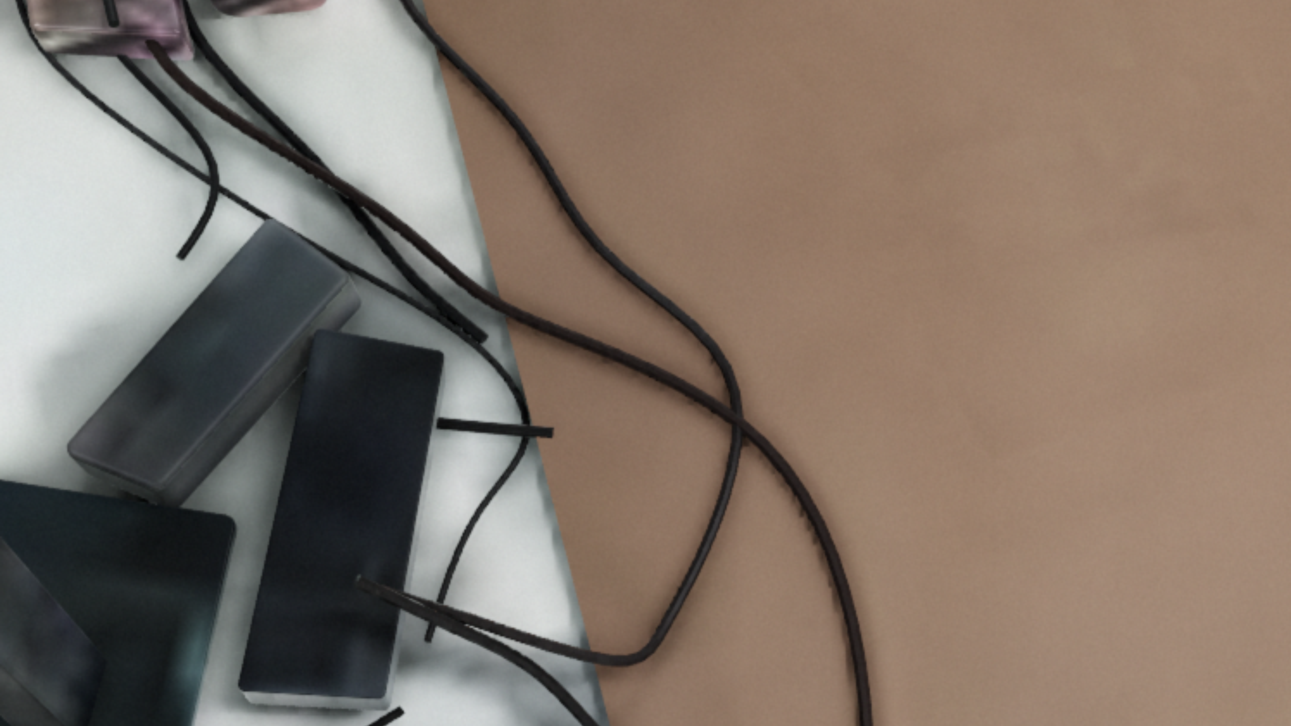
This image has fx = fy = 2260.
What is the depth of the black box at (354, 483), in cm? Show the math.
Actual size: about 15.8 cm
Opposite edges: (312, 706), (382, 339)
Size in the image = sqrt((382 - 312)^2 + (706 - 339)^2) = 374 px
Depth = focal length * actual size / size in the image = 2260 * 15.8 / 374 = 95.5 cm
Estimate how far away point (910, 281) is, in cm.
99.5
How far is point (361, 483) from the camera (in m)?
0.926
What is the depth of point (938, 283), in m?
0.996
